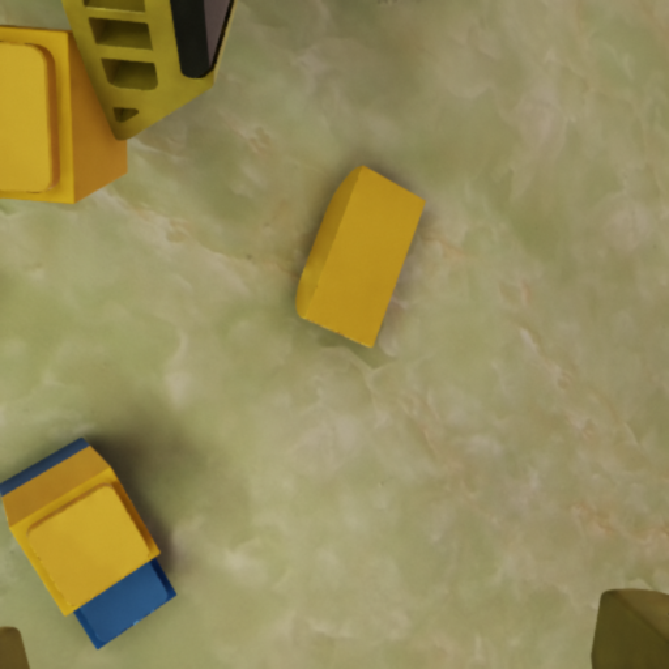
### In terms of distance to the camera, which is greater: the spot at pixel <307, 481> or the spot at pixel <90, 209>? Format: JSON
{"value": "spot at pixel <307, 481>"}

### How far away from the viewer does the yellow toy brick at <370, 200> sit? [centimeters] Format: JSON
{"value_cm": 30}

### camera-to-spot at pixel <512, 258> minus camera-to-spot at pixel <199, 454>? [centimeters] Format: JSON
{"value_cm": 6}

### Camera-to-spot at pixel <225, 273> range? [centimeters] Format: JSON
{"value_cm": 30}

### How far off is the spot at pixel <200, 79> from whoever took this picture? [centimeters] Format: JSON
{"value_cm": 15}

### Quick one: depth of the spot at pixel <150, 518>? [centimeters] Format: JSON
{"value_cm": 29}

